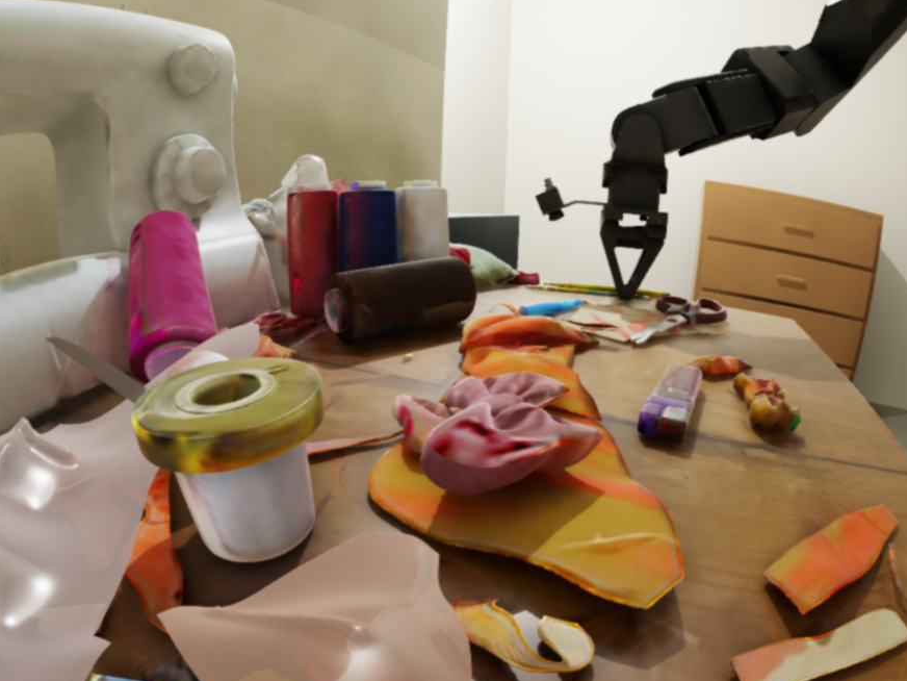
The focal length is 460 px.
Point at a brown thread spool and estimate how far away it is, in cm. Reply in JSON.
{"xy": [369, 310], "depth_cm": 29.0}
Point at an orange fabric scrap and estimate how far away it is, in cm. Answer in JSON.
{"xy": [844, 550], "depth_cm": 11.5}
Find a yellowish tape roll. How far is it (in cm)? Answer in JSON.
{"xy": [172, 428], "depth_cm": 9.2}
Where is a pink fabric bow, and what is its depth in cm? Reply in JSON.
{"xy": [501, 418], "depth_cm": 15.5}
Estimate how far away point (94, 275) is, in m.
0.211
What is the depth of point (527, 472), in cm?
12.9
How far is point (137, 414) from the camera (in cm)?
9.6
